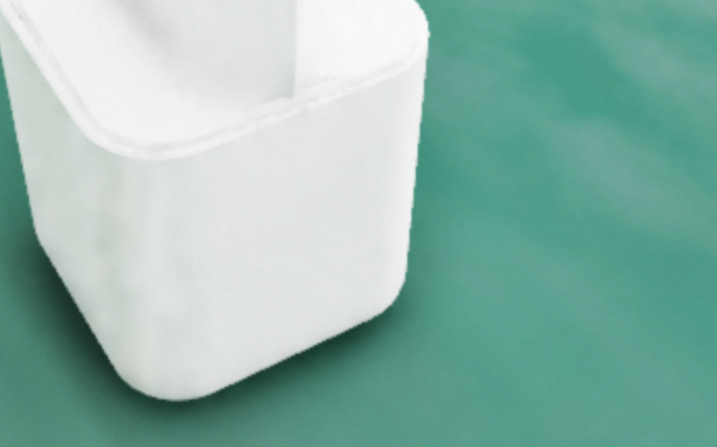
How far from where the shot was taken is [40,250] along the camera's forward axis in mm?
171

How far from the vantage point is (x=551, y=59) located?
0.643 ft

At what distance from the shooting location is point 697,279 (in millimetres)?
172

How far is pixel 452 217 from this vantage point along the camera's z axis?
0.580ft

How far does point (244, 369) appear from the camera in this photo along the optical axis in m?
0.156

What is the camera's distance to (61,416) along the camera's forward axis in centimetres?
15.6

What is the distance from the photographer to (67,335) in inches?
6.43
